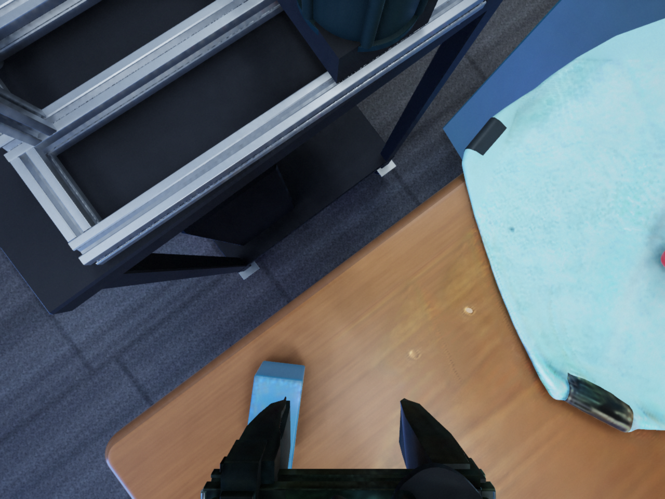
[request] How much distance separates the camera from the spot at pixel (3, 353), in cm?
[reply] 86.4
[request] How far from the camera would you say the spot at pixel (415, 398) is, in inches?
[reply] 8.5
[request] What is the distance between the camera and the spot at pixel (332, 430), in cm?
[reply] 21.3
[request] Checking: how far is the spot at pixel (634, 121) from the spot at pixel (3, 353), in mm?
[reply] 1402
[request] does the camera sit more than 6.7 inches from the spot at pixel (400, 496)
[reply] No.
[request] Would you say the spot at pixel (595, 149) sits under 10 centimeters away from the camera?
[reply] No.
